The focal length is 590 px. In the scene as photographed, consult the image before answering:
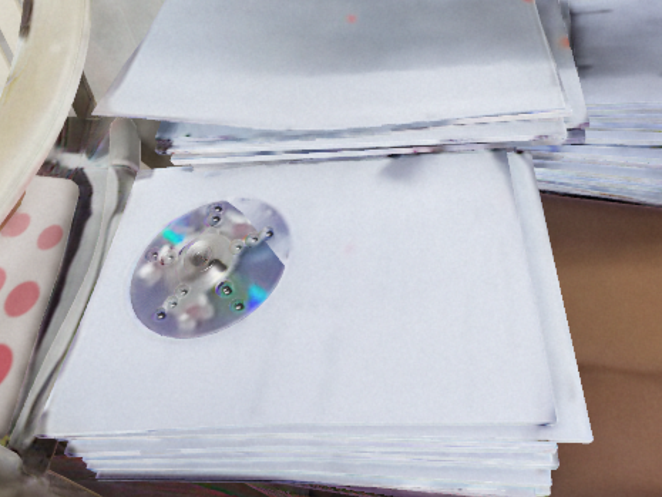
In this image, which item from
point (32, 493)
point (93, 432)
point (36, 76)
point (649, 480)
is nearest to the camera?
point (649, 480)

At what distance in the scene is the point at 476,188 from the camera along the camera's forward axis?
0.386m

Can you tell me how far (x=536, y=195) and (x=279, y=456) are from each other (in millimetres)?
233

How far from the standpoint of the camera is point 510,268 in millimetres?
348

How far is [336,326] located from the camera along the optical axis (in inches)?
14.55

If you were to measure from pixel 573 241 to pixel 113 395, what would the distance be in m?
0.336

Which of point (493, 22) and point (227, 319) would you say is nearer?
point (227, 319)

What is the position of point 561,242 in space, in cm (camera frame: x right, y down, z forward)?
(17.3, -0.6, 43.2)

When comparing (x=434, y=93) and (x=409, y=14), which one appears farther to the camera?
(x=409, y=14)

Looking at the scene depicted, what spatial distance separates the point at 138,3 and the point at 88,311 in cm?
55.4

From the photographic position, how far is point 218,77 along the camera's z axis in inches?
16.64

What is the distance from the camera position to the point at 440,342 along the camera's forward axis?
0.340 meters

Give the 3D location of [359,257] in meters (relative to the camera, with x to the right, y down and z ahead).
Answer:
(0.020, 0.004, 0.390)

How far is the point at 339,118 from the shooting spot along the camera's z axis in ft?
1.281

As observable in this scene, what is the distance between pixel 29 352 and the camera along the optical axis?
0.527 m

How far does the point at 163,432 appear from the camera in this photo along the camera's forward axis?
1.221 feet

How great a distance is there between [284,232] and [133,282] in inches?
4.55
